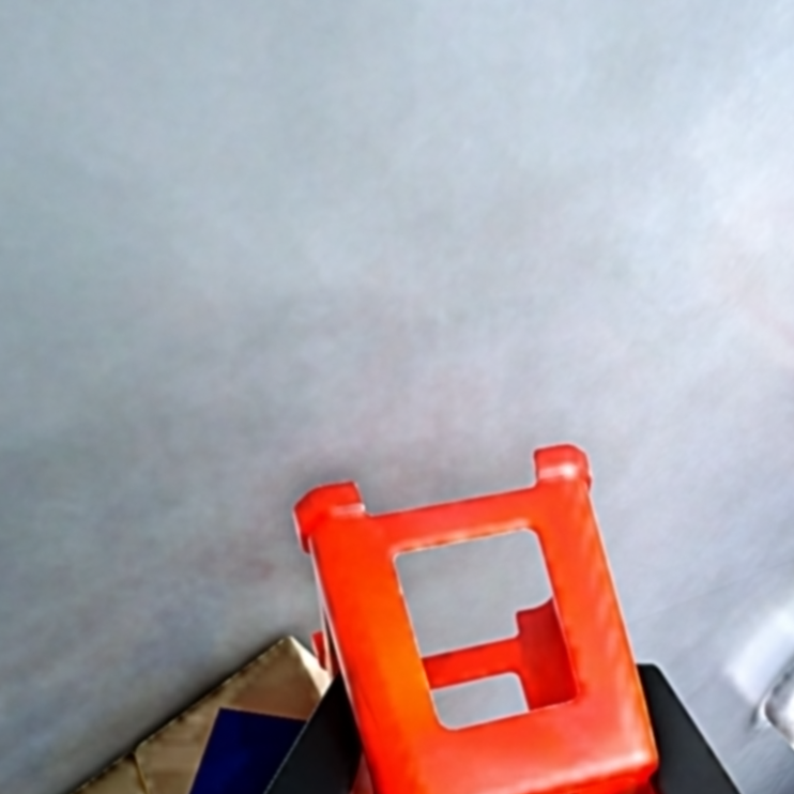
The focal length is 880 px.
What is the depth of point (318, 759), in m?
0.093
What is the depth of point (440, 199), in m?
0.110
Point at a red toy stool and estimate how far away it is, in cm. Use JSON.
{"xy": [520, 791], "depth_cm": 8.7}
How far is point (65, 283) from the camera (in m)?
0.089
